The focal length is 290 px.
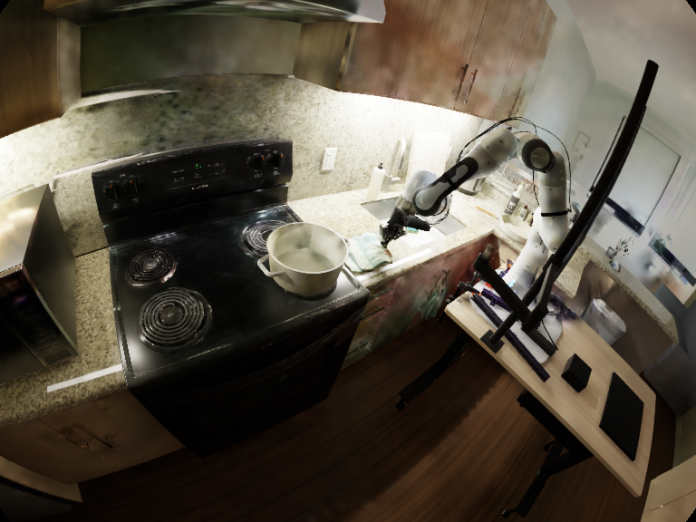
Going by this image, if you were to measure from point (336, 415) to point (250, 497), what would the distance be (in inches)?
25.79

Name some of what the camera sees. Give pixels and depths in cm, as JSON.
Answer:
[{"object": "white pot", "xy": [319, 256], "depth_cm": 100.1}, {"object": "oven door", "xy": [261, 389], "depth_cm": 91.0}, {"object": "stove coil", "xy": [171, 318], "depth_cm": 68.6}, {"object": "cupboard door", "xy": [517, 72], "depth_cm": 126.9}]

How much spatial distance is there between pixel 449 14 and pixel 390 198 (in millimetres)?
1034

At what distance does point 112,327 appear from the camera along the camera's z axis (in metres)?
0.661

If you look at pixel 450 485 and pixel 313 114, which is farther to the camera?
pixel 450 485

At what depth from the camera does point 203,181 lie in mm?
916

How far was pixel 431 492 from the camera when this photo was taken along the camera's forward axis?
117.9cm

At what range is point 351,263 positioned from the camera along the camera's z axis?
1.100m

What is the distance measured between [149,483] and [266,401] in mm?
854

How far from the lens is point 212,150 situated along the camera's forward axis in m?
0.889

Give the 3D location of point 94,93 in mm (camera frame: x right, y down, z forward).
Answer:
(-772, -510, 554)

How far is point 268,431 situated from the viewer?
130.9 centimetres

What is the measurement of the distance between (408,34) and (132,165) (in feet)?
3.306

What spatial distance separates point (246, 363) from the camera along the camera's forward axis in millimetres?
750

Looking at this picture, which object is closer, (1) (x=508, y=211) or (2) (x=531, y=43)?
(2) (x=531, y=43)

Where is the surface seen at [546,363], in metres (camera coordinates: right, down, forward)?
(0.781, 0.404, 0.924)

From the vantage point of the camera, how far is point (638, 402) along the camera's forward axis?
2.503 feet

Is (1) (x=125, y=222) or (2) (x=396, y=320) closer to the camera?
(1) (x=125, y=222)
